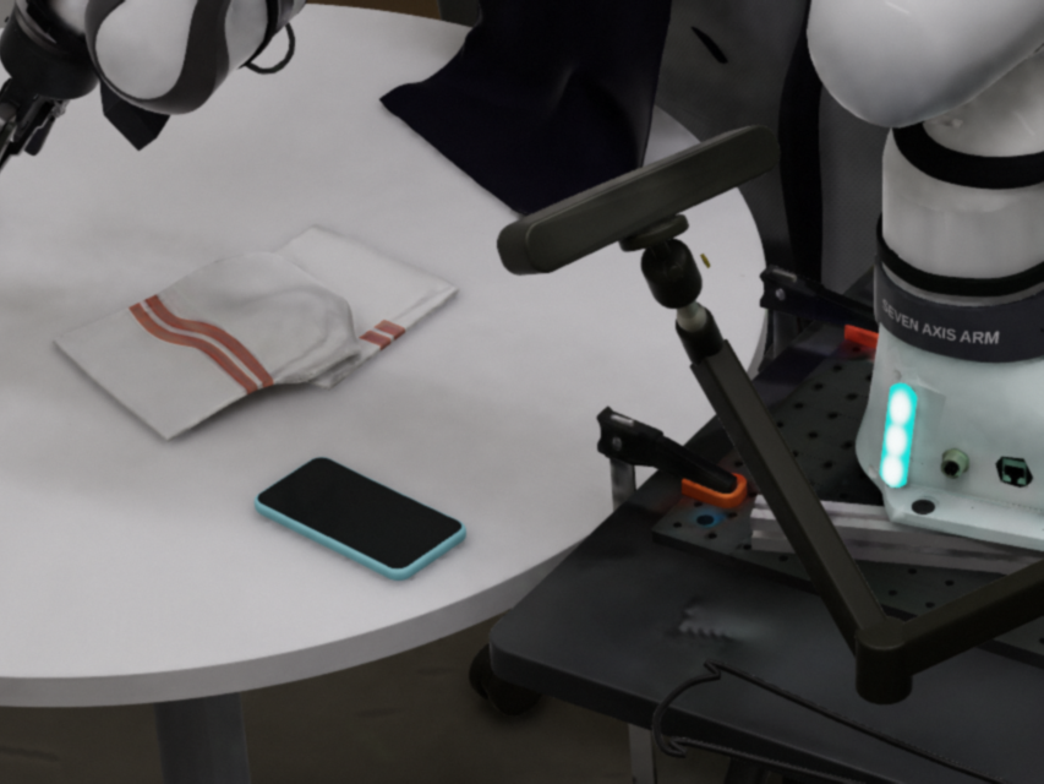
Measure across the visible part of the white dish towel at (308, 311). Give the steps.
Physical size ≈ 26.2 cm
Opposite edges: (103, 389), (423, 268)
Size in pixels = sqrt((423 - 103)^2 + (389 - 268)^2) = 342 px
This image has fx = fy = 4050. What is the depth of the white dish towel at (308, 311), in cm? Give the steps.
Depth = focal length * physical size / size in pixels = 4050 * 26.2 / 342 = 310.3 cm
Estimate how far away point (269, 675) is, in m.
2.625
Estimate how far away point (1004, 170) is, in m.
2.386
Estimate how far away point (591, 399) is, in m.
2.835
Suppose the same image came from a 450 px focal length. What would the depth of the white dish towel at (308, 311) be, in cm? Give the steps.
Depth = focal length * physical size / size in pixels = 450 * 26.2 / 342 = 34.5 cm
